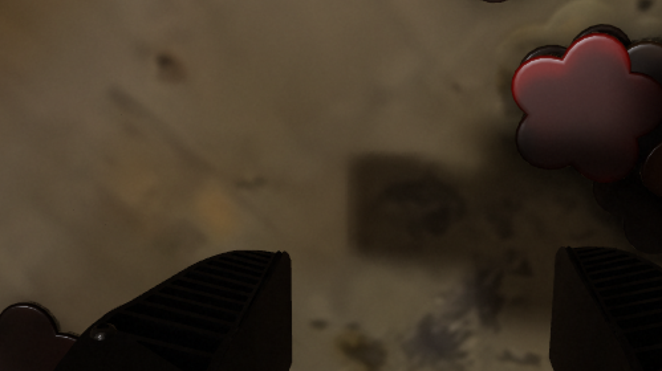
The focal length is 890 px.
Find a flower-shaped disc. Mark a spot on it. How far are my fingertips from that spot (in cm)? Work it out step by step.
Where the fingertips would meet: pixel (421, 288), depth ≈ 18.2 cm
Flower-shaped disc: pixel (585, 125), depth ≈ 23.6 cm
Ahead = object depth - fingertip depth = 23.6 - 18.2 = 5.4 cm
Right of the fingertips ≈ 4.3 cm
Down from the fingertips ≈ -3.4 cm
Total distance = √(ahead² + right² + down²) = √(5.4² + 4.3² + (-3.4)²) = 7.7 cm
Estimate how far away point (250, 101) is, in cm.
24.6
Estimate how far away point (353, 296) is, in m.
0.27
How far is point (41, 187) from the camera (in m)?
0.25
